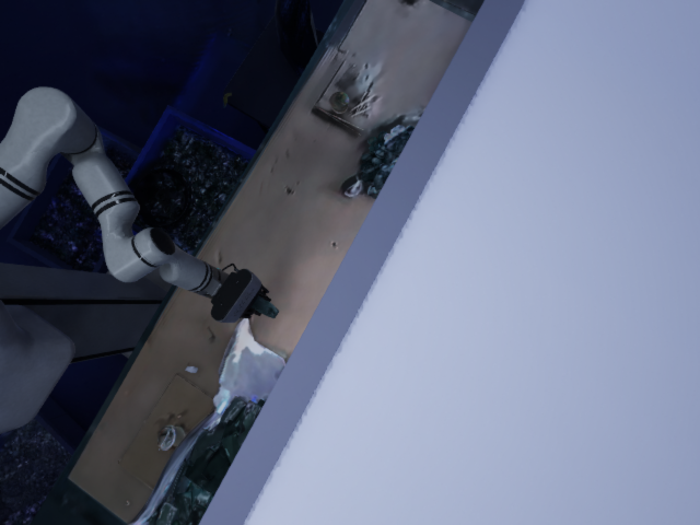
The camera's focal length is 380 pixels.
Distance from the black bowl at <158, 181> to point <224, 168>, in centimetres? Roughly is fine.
Around 23 cm.
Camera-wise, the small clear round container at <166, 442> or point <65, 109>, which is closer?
Point <65, 109>.
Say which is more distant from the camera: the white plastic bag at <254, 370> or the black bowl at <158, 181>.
The black bowl.
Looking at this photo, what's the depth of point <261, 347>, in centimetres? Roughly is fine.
Around 91 cm.
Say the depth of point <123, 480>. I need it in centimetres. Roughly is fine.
Around 91 cm.
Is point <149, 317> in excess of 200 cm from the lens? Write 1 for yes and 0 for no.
0
